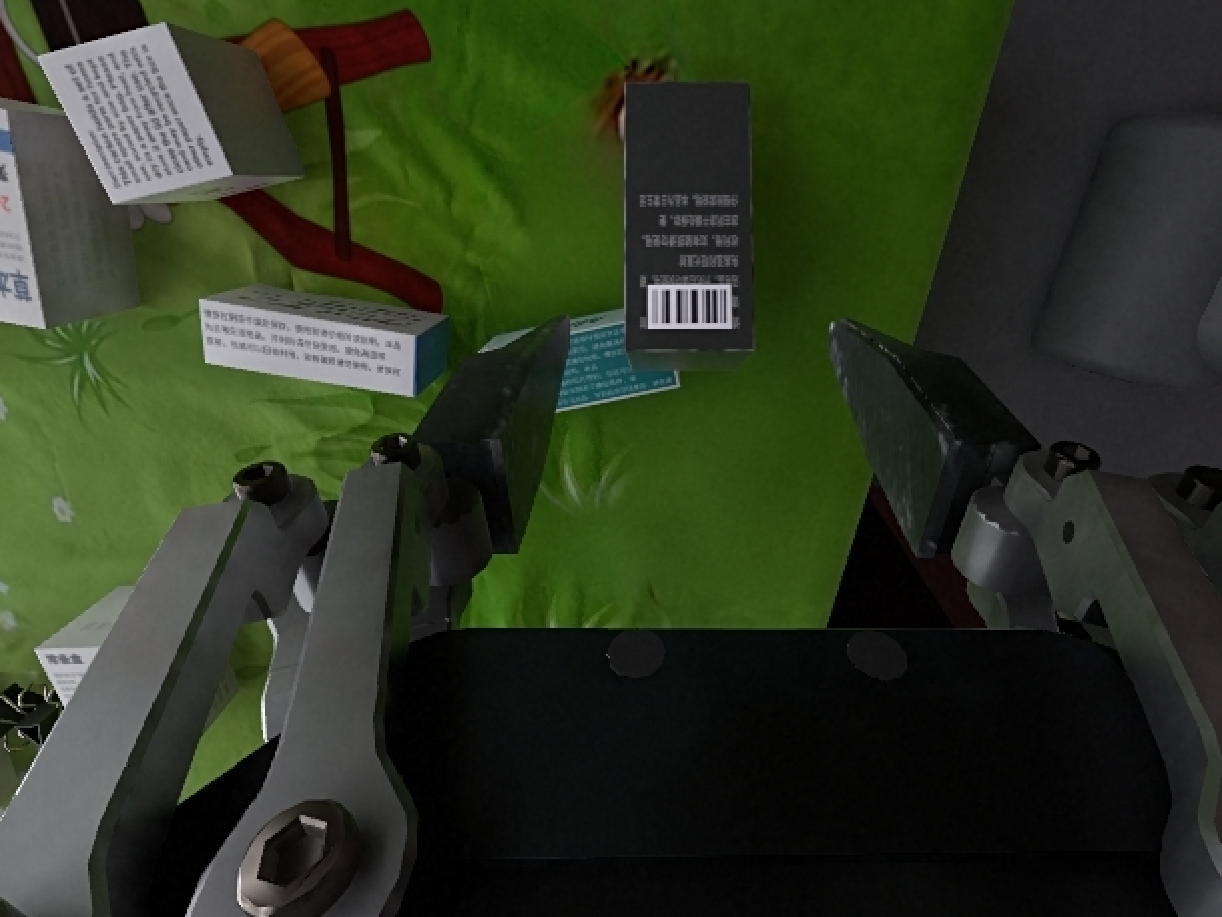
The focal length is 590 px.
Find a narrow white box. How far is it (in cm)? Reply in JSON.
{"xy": [350, 358], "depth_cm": 20.3}
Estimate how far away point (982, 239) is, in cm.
49.9
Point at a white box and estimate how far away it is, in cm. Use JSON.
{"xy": [137, 125], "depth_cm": 17.1}
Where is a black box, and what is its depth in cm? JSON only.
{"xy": [699, 275], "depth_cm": 16.7}
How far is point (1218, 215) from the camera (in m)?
0.415
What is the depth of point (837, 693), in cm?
4.3
